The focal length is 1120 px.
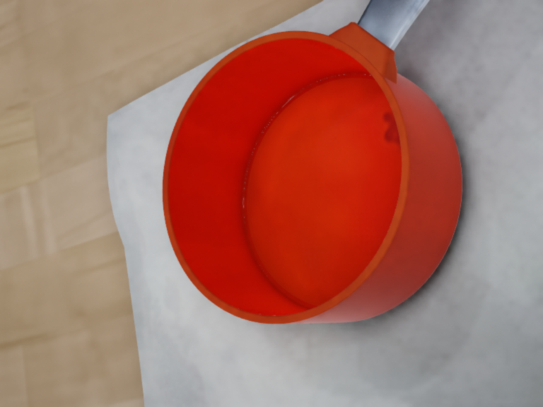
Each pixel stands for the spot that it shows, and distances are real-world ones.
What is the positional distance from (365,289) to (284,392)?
5.9 centimetres

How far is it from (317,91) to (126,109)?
0.231 ft

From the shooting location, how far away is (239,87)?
11.83 inches

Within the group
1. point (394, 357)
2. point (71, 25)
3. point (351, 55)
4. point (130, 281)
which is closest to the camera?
point (351, 55)

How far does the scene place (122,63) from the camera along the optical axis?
0.361m

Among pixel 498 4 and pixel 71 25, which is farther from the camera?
pixel 71 25

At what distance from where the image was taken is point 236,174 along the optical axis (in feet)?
1.041

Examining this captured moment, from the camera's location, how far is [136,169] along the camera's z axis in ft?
1.141

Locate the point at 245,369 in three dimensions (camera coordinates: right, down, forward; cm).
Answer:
(-0.7, 4.7, 31.7)

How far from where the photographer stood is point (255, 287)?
0.302 meters

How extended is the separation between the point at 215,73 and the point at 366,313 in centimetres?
7.3

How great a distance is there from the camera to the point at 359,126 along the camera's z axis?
30.2 centimetres

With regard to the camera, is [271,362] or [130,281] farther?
[130,281]

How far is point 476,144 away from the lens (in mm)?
286

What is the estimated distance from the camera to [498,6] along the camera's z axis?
0.942 feet

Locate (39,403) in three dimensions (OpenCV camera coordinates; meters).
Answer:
(-0.075, 0.065, 0.364)

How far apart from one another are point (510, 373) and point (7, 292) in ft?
0.595
